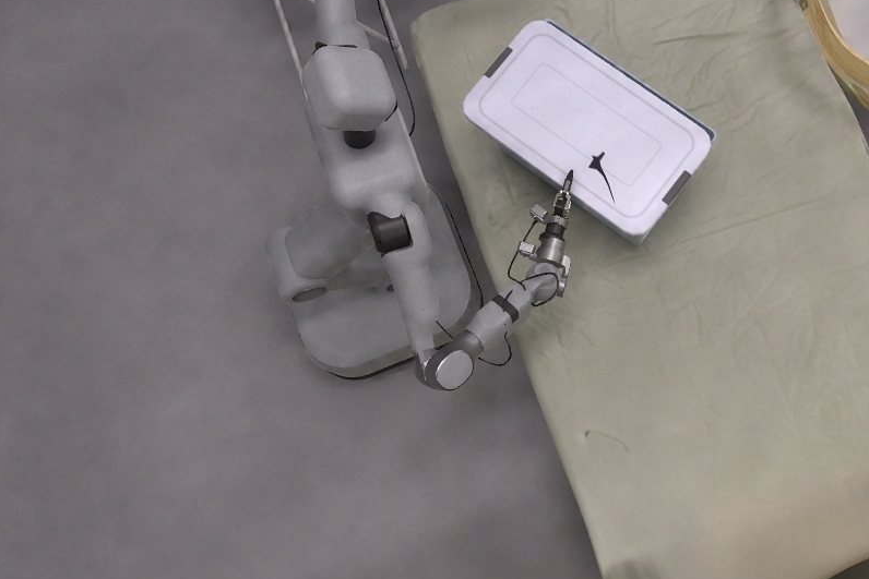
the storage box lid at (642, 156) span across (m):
0.4
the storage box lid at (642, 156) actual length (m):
0.6
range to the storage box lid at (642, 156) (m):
2.2
